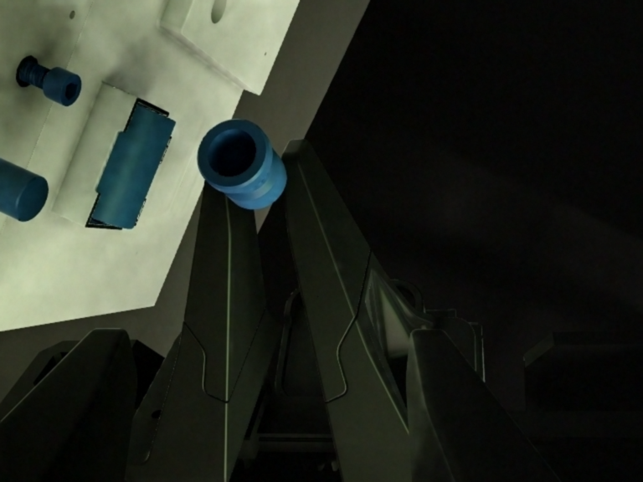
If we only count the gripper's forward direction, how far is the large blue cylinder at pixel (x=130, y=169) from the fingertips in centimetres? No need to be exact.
23
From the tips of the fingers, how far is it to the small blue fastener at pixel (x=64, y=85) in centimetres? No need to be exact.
21
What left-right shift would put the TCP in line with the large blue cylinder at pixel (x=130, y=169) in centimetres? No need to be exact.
left 8
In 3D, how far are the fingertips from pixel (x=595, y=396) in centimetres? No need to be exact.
14
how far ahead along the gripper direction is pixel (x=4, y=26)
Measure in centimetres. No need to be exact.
19
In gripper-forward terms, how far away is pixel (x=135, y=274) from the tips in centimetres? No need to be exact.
30
